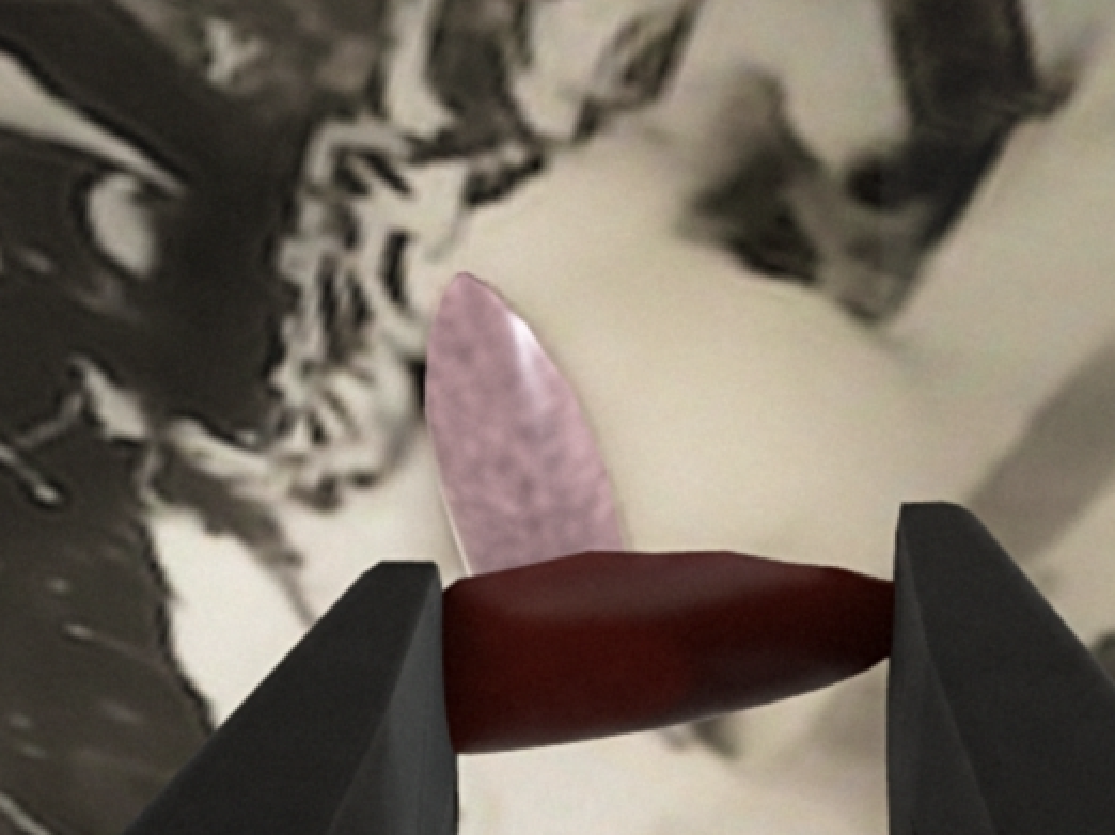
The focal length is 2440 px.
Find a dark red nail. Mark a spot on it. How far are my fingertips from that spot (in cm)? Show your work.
Where the fingertips would meet: at (669, 635), depth: about 11.2 cm
Dark red nail: at (654, 624), depth: about 10.8 cm
Ahead = object depth - fingertip depth = 10.8 - 11.2 = -0.4 cm
Right of the fingertips: about -0.1 cm
Down from the fingertips: about -0.1 cm
Distance = sqrt(ahead^2 + right^2 + down^2) = sqrt((-0.4)^2 + (-0.1)^2 + (-0.1)^2) = 0.4 cm
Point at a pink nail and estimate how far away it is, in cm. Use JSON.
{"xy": [517, 406], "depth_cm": 14.5}
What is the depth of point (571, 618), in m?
0.108
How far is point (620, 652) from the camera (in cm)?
10.8
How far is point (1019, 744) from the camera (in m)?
0.081
